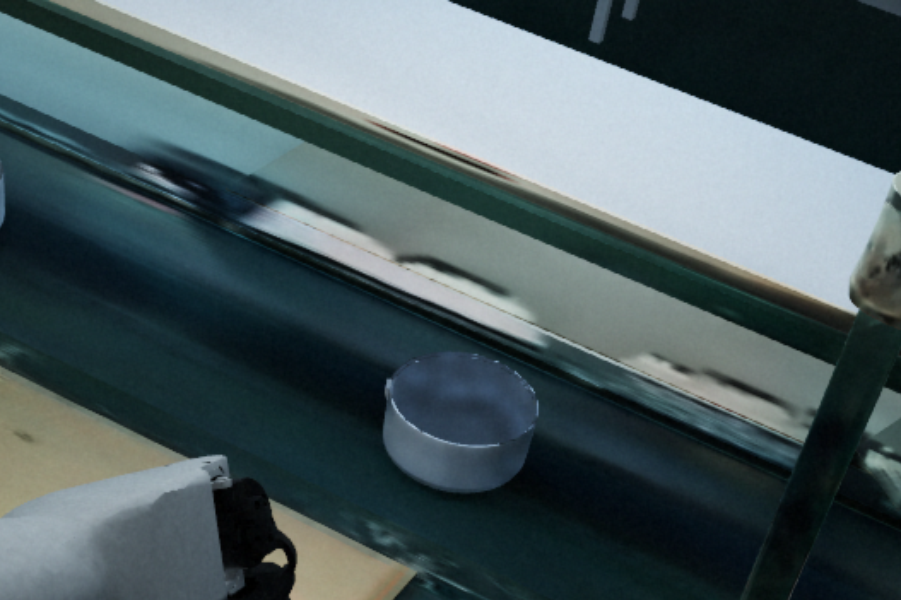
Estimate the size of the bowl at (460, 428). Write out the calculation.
Physical size ≈ 17.3 cm
Opposite edges: (385, 422), (536, 422)
Apparent size = 536 − 385 = 151 px
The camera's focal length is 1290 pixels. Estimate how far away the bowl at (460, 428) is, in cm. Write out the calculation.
Distance = focal length × physical size ÷ apparent size = 1290 × 17.3 ÷ 151 = 147.8 cm
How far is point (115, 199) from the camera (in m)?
1.757
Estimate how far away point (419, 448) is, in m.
1.398
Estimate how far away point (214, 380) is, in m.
1.502
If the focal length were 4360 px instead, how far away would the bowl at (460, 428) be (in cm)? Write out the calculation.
Distance = focal length × physical size ÷ apparent size = 4360 × 17.3 ÷ 151 = 499.5 cm
